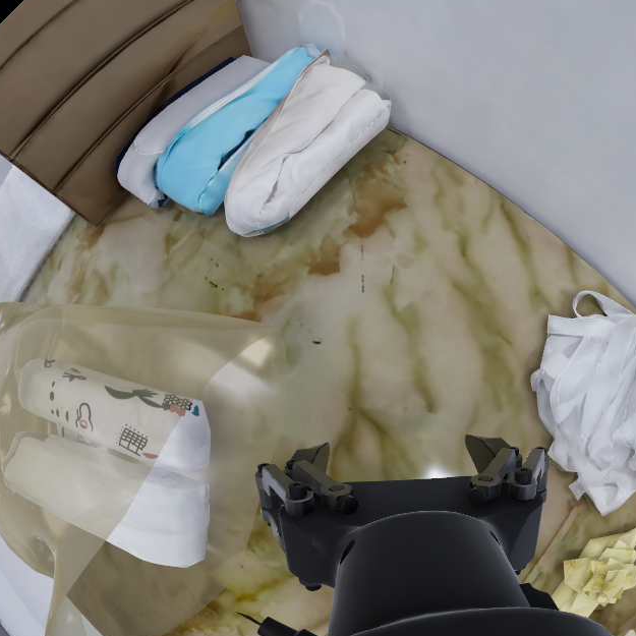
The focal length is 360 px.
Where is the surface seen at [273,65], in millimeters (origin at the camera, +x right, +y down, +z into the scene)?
(-66, -301, 361)

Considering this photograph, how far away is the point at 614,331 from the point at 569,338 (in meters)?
0.047

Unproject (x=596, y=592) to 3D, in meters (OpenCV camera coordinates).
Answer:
(0.258, 0.253, 0.191)

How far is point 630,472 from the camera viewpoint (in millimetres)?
223

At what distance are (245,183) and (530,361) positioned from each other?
1.051ft

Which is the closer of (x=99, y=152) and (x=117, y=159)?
(x=99, y=152)

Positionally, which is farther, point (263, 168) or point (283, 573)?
point (263, 168)

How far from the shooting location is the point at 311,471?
130 mm

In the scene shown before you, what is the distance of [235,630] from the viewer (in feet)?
0.875

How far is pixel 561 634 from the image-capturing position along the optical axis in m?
0.024

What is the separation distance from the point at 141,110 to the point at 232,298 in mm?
276

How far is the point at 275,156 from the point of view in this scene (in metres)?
0.338

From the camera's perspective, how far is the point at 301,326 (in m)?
0.340

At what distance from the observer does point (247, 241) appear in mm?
375

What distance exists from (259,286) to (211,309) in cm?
5.5

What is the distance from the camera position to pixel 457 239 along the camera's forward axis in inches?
13.45
